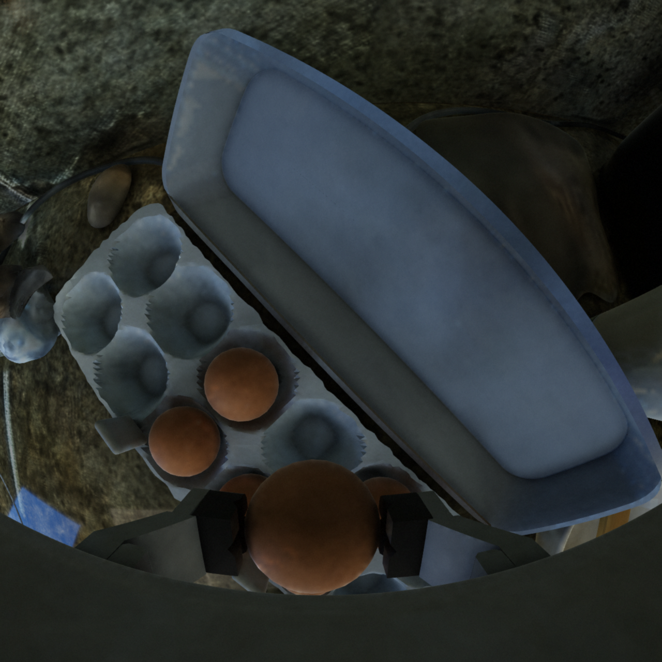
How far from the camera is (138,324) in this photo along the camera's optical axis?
15.9cm

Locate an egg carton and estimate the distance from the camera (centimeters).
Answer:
(370, 234), 14.4 centimeters

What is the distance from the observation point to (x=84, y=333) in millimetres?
171

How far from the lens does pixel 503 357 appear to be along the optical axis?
134 mm

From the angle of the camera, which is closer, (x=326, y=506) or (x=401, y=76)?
(x=326, y=506)

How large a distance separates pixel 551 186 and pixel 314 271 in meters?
0.20

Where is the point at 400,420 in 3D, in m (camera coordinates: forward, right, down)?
(0.159, 0.035, 0.046)

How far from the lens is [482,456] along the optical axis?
16.2 centimetres

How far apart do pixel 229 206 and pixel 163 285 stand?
0.195 feet

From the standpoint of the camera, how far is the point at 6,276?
0.11m

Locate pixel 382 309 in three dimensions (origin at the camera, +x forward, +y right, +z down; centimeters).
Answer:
(16.1, 2.6, -1.1)

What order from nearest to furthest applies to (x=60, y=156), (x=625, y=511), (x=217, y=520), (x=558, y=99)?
(x=217, y=520), (x=625, y=511), (x=60, y=156), (x=558, y=99)

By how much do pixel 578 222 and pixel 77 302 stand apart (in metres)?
0.37

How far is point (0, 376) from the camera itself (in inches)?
7.06

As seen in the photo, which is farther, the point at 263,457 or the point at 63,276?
the point at 63,276

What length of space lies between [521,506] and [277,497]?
157 mm

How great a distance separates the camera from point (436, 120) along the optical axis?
0.21 metres

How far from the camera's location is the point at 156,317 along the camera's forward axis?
0.17 meters
